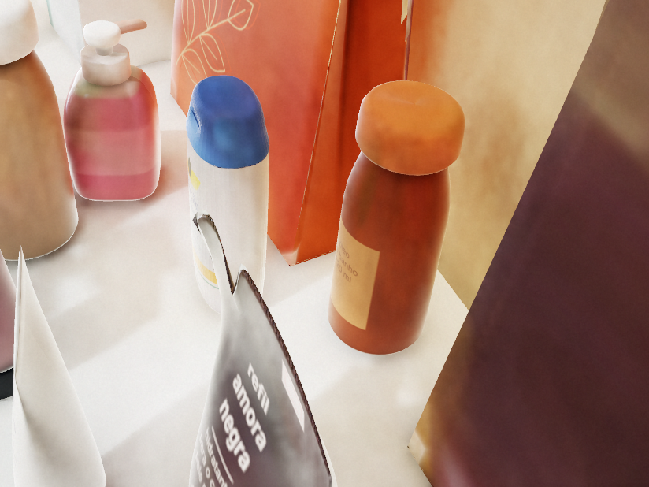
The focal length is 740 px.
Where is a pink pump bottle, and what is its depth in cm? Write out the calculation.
Position in the image: (100, 97)
Endpoints: (104, 20), (117, 200)
Apparent span = sqrt((117 - 104)^2 + (200 - 20)^2) = 180 px
True span ≈ 11.8 cm
Depth = focal length * true span / apparent span = 740 * 11.8 / 180 = 48.5 cm
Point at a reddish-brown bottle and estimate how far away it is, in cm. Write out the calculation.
Position in the image: (383, 202)
Endpoints: (336, 247), (437, 266)
Apparent span = sqrt((437 - 336)^2 + (266 - 247)^2) = 103 px
True span ≈ 5.5 cm
Depth = focal length * true span / apparent span = 740 * 5.5 / 103 = 39.5 cm
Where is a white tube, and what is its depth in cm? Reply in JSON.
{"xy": [60, 428], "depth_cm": 26.6}
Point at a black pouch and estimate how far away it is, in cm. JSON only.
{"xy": [282, 429], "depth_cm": 23.7}
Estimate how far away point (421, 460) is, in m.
0.376
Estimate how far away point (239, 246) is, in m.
0.396
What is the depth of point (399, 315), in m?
0.406
